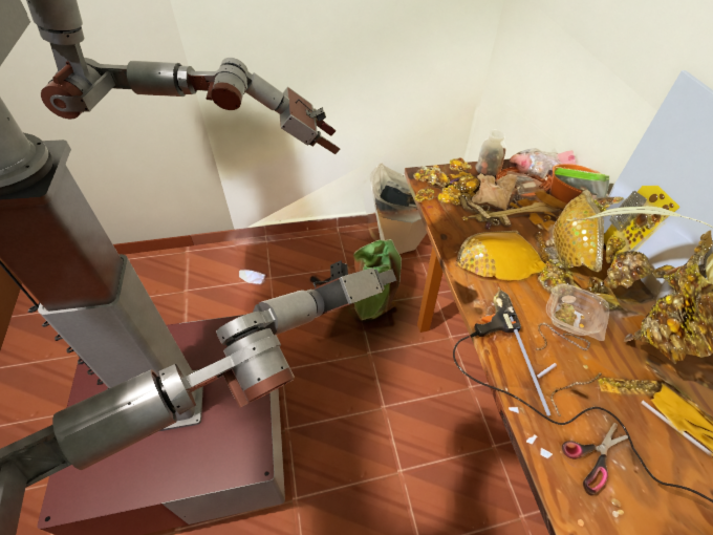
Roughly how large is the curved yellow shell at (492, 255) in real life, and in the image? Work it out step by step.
True span: about 21.7 cm
Edges: (457, 255), (538, 255)
Apparent span = 538 - 457 = 81 px
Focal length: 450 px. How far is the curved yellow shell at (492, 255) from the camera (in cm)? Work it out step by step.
Depth = focal length * true span / apparent span = 450 * 21.7 / 81 = 120.6 cm
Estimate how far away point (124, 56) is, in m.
1.50
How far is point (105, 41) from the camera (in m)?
1.45
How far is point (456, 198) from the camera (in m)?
1.28
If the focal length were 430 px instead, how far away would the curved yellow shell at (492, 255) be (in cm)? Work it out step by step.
Depth = focal length * true span / apparent span = 430 * 21.7 / 81 = 115.2 cm
